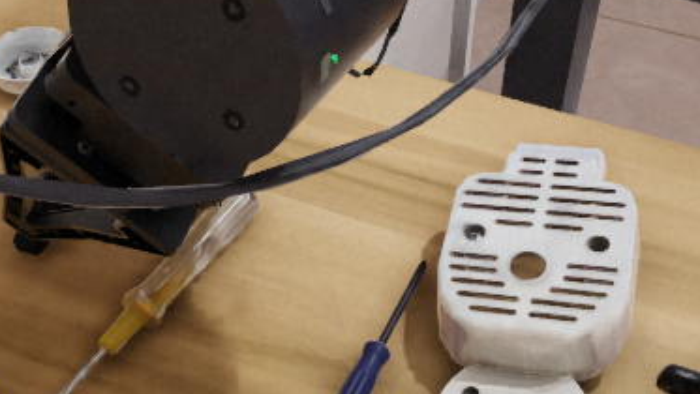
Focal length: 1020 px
How far from the camera would you say the white motor cover near [509, 391] is?
A. 36cm
B. 4cm
C. 9cm
D. 17cm
Answer: A
From the camera's point of view, is the blue screwdriver near [365, 376] more than 69cm away?
A. No
B. Yes
Answer: A
Depth of point [23, 207] from the viewer?
A. 123cm
B. 36cm
C. 67cm
D. 226cm
Answer: B
How much more distant from the viewpoint is point [331, 188] than point [590, 289]?
A. 25cm
B. 14cm
C. 8cm
Answer: C
please estimate depth for point [639, 308]
A. 80cm
B. 39cm
Answer: B
Does point [166, 304] fall at a range of less than 60cm from the camera?
A. Yes
B. No
Answer: A
Please report the distance between the lens and point [608, 346].
A. 268cm
B. 137cm
C. 70cm
D. 36cm
Answer: D
I'm wondering how far point [590, 289] is from the white motor cover near [509, 391].
A. 2cm
B. 7cm
C. 3cm
D. 5cm
Answer: D
